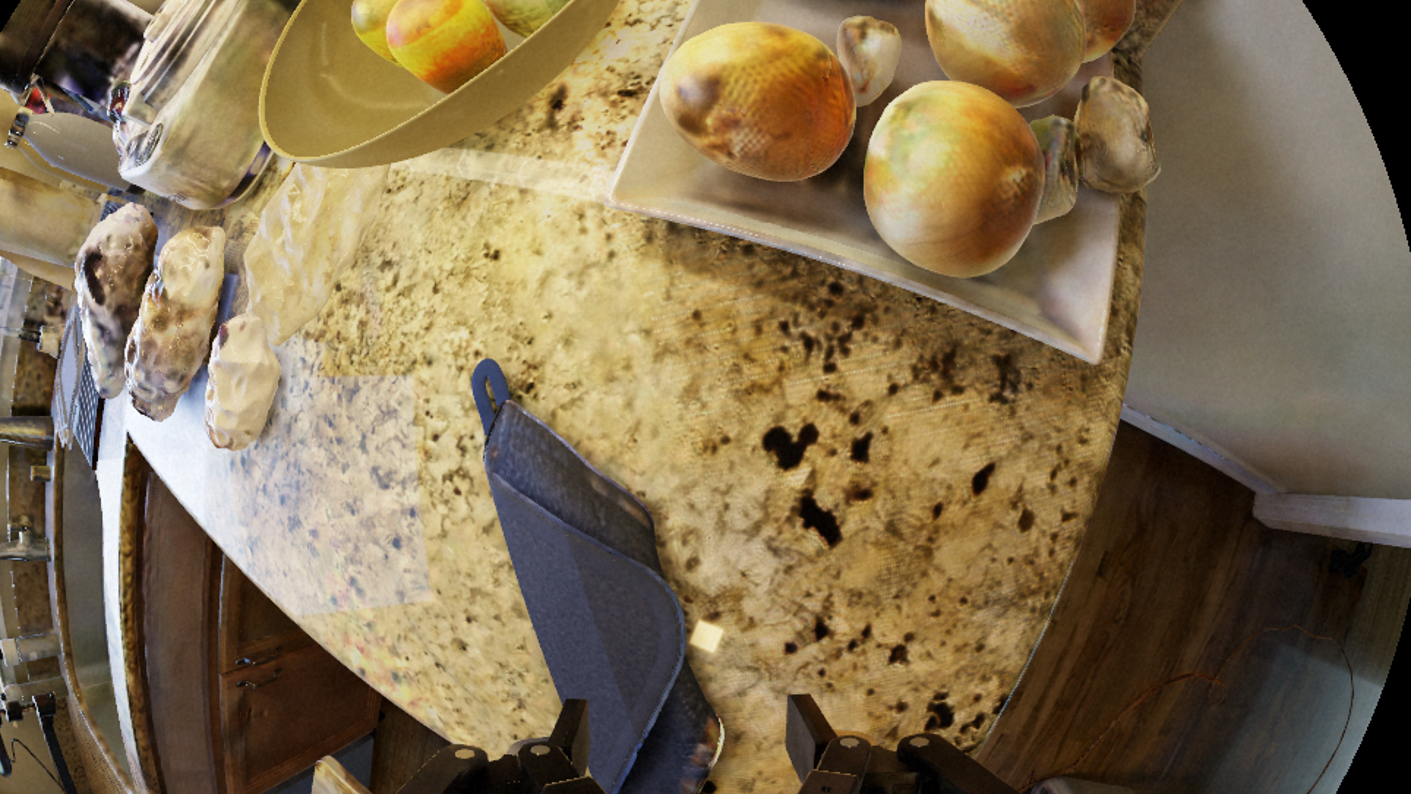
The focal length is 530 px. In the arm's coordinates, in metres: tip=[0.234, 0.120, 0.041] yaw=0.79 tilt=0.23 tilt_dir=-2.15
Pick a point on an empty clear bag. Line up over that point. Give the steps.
Empty clear bag: at (305, 236)
Where the gripper would land: (722, 630)
Error right in the image ≈ -0.284 m
Error up in the image ≈ 0.244 m
Image right, in the arm's axes = (cos(yaw), sin(yaw)) = (cos(0.79), sin(0.79)) = (0.704, 0.710)
Image up, in the arm's axes = (-sin(yaw), cos(yaw)) = (-0.710, 0.704)
Move = error right × image right + error up × image up = -0.284 × (0.704, 0.710) + 0.244 × (-0.710, 0.704) = (-0.373, -0.030) m
Goal = tip + move = (0.234, 0.120) + (-0.373, -0.030) = (-0.139, 0.090) m
Length of the move = √((-0.373)² + (-0.030)²) = 0.374 m
Lined up to begin with (within 0.02 m)? 0.374 ≥ 0.02, so no
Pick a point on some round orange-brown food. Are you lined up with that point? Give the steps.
Round orange-brown food: at (794, 128)
Where the gripper would land: (722, 630)
Error right in the image ≈ 0.043 m
Error up in the image ≈ 0.234 m
Image right, in the arm's axes = (cos(yaw), sin(yaw)) = (cos(0.79), sin(0.79)) = (0.704, 0.710)
Image up, in the arm's axes = (-sin(yaw), cos(yaw)) = (-0.710, 0.704)
Move = error right × image right + error up × image up = 0.043 × (0.704, 0.710) + 0.234 × (-0.710, 0.704) = (-0.136, 0.195) m
Goal = tip + move = (0.234, 0.120) + (-0.136, 0.195) = (0.098, 0.315) m
Length of the move = √((-0.136)² + 0.195²) = 0.238 m
Lined up (within 0.02 m)? 0.238 ≥ 0.02, so no
